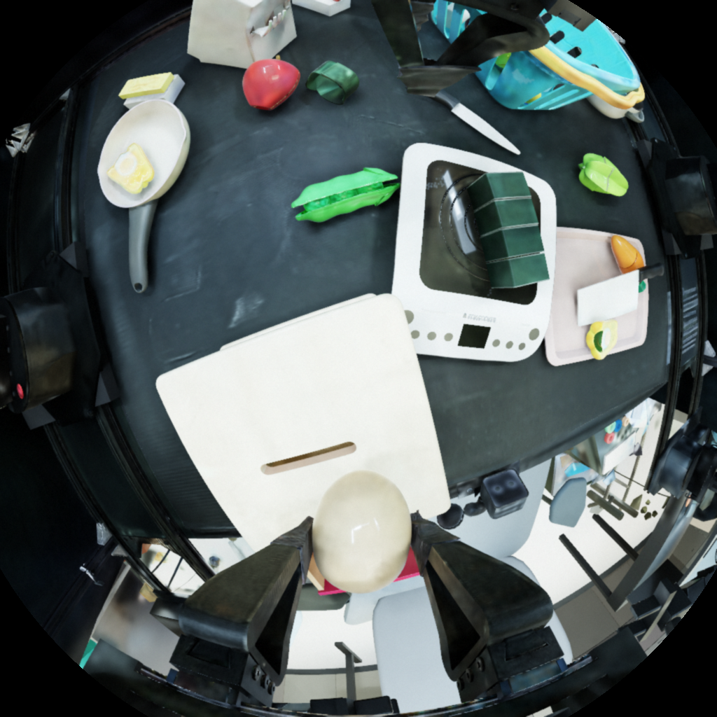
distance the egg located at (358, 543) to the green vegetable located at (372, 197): 9.1 in.
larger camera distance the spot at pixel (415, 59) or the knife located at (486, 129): The knife located at (486, 129).
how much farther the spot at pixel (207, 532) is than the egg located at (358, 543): 8.3 in.
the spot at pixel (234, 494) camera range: 6.3 in.
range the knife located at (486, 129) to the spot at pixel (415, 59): 8.6 in.
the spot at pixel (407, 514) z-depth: 4.0 in.
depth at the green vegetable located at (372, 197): 8.2 in.
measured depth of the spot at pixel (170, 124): 6.9 in.
